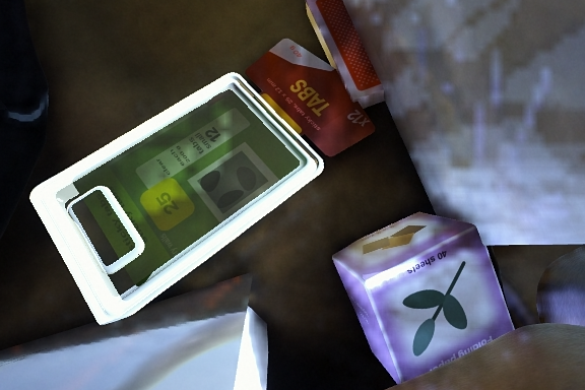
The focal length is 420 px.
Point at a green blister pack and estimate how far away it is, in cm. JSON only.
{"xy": [143, 235], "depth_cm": 22.4}
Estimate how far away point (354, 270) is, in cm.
20.2
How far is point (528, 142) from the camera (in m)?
0.123
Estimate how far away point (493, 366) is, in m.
0.139
